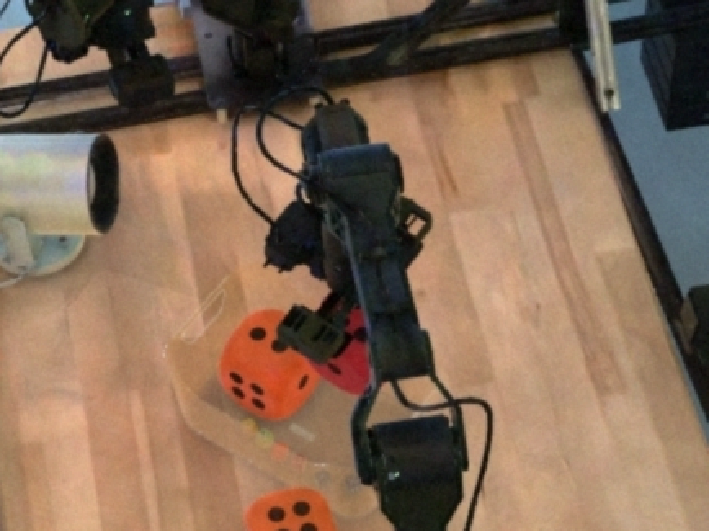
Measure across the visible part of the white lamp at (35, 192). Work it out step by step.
Actual size ≈ 16.1 cm
Edge pixels: (35, 133), (35, 276)
Size in the image = 276 - 133 = 143 px
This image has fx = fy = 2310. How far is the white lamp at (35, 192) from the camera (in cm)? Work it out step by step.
Depth = focal length · actual size / size in the image = 2310 · 16.1 / 143 = 260.1 cm
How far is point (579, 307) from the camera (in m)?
2.42
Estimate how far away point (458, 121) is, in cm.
259.1
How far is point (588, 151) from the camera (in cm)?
254.9
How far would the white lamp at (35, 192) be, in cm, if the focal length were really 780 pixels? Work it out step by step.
Depth = focal length · actual size / size in the image = 780 · 16.1 / 143 = 87.8 cm
